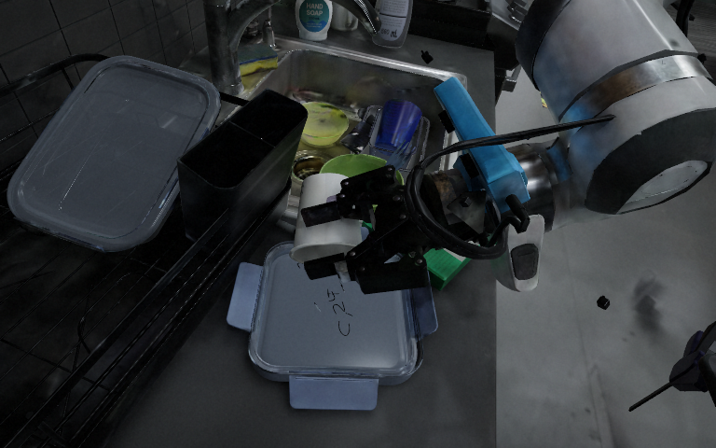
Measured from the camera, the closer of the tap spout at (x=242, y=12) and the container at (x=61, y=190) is the container.
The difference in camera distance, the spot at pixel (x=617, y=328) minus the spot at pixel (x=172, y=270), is one hundred twenty-three centimetres.
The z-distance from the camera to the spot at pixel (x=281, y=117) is forty-five centimetres.
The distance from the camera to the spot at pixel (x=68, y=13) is fifty-three centimetres.
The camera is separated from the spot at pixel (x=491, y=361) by forty-two centimetres.
